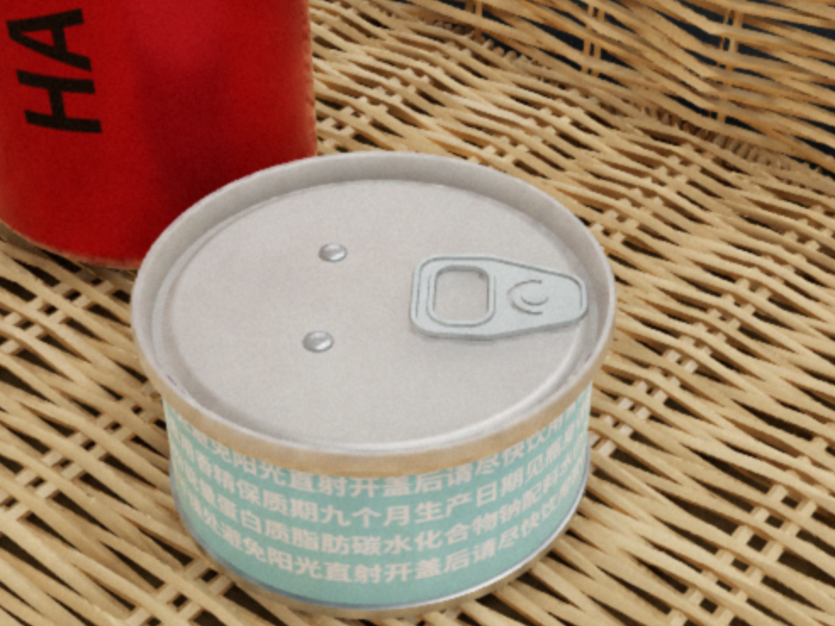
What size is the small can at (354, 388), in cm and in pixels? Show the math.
Real size: about 5.7 cm
Endpoints: (168, 435), (615, 323)
Size in pixels = sqrt((615 - 168)^2 + (435 - 323)^2) = 461 px
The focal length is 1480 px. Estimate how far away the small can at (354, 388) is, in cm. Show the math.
Depth = focal length * real size / size in pixels = 1480 * 5.7 / 461 = 18.3 cm
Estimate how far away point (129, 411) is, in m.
0.214
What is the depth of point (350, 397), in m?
0.178
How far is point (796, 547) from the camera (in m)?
0.205
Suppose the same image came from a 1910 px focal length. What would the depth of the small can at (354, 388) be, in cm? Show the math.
Depth = focal length * real size / size in pixels = 1910 * 5.7 / 461 = 23.6 cm
